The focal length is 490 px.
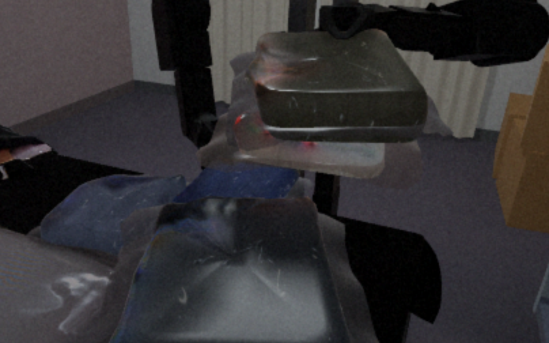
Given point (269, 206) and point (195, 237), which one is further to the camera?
point (269, 206)

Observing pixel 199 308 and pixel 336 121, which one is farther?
pixel 336 121

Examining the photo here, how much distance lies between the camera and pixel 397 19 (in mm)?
729

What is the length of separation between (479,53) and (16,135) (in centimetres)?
91.5

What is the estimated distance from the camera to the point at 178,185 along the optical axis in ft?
2.690

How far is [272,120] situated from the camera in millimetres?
428

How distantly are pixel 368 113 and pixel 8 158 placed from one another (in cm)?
81.2

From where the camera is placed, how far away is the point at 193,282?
34.2cm

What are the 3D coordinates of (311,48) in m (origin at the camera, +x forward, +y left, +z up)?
(0.542, -0.040, 0.133)

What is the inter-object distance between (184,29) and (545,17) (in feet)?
2.306

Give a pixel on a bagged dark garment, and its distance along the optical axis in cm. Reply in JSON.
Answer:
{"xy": [231, 338], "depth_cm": 29.3}

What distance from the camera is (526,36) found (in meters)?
0.817

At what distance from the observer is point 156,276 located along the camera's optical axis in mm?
344

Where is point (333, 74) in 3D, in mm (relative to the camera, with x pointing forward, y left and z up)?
(469, -55, 91)

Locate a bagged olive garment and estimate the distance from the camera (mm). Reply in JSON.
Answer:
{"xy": [351, 71], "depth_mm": 475}

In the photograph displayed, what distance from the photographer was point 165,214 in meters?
0.438

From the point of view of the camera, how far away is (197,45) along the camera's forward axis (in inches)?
43.42

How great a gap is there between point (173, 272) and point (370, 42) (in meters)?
0.353

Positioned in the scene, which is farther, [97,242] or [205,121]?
[205,121]
